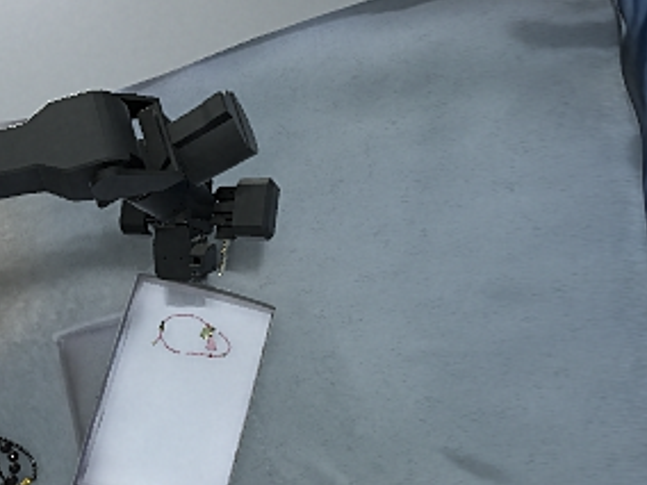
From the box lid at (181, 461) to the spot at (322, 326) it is 0.27 meters.
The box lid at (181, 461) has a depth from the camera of 0.58 meters.
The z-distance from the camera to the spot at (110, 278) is 0.66 meters.
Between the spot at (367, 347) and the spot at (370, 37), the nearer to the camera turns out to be the spot at (367, 347).
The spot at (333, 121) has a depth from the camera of 0.79 meters.
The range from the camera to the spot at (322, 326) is 0.69 meters.
